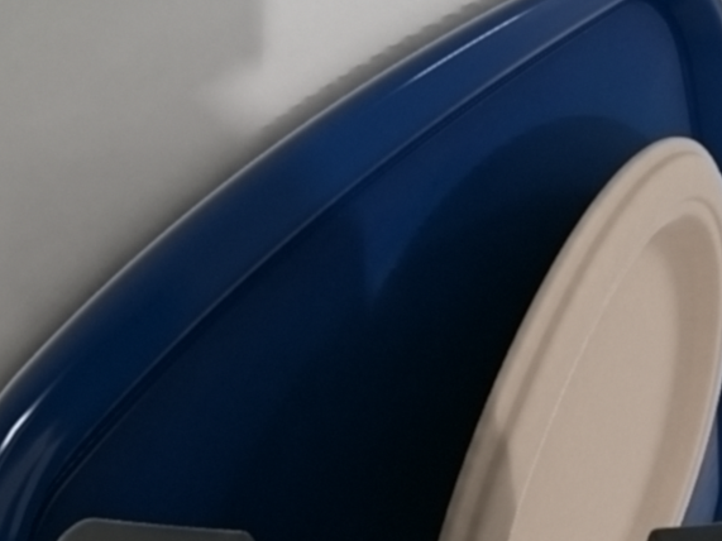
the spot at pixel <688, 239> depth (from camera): 177 mm
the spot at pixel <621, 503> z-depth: 211 mm
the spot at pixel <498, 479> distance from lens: 89 mm
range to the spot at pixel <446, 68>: 108 mm
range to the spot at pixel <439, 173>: 133 mm
